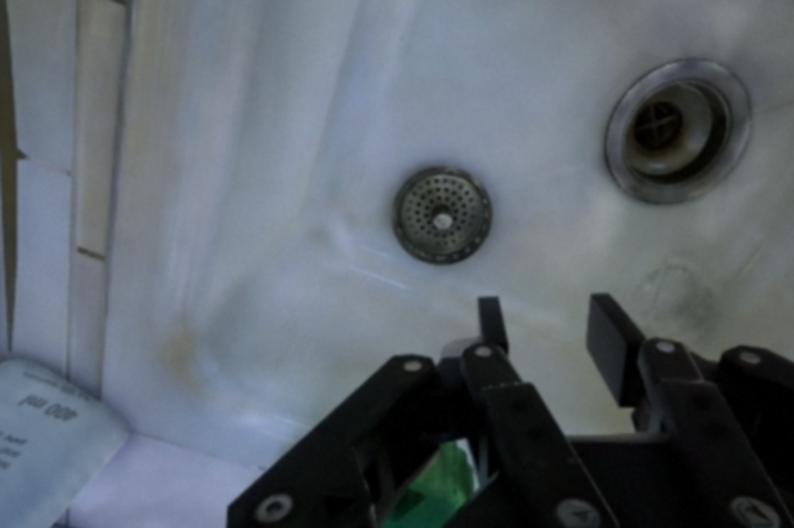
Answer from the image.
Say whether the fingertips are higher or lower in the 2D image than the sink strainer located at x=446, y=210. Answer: lower
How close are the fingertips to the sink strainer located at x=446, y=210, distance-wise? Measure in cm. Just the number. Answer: 24.6
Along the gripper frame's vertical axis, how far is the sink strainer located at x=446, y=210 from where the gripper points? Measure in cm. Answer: down 1.3
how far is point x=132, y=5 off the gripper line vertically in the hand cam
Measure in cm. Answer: up 10.6
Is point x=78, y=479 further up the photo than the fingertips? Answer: no
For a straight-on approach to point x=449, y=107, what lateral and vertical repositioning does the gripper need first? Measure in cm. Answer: left 3.7 and up 6.9
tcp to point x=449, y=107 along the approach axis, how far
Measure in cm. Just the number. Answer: 24.7
